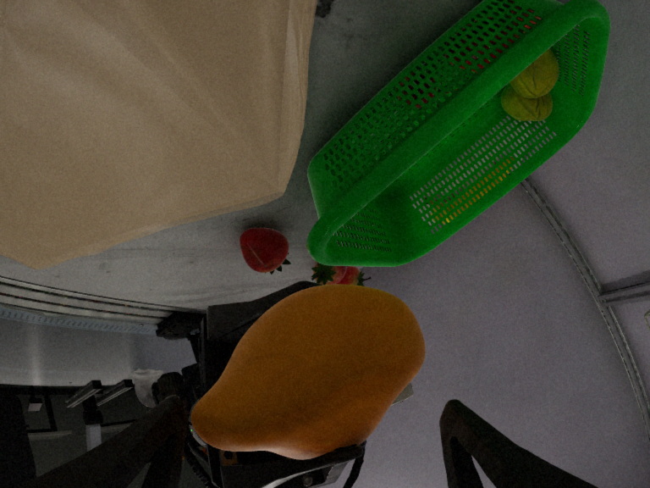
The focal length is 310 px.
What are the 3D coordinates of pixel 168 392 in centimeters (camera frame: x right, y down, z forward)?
(-49.6, 46.9, 81.0)

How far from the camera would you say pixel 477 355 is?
63.4 centimetres

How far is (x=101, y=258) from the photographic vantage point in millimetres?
296

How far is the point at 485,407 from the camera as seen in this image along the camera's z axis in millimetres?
592

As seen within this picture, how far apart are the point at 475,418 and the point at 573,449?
2.670ft

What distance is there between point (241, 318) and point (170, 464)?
0.268 feet

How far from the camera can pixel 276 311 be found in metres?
0.11

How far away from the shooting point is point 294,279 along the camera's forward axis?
60.6 cm

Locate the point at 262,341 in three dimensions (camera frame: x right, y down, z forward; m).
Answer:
(-0.020, 0.031, 0.093)

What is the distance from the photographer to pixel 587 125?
33.7 cm

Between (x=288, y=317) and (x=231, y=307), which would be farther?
(x=231, y=307)

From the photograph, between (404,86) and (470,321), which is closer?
(404,86)

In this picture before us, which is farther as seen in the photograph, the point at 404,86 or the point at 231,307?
the point at 404,86

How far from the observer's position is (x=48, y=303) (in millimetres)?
311

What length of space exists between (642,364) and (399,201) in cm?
71.1

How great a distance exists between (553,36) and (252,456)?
0.33 metres

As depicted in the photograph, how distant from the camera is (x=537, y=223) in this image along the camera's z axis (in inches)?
25.12

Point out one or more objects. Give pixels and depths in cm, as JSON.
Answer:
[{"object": "orange yellow fake fruit", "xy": [280, 369], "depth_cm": 8.0}, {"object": "green plastic basket", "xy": [373, 190], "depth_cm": 22.4}, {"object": "red fake fruit", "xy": [267, 249], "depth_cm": 37.6}]
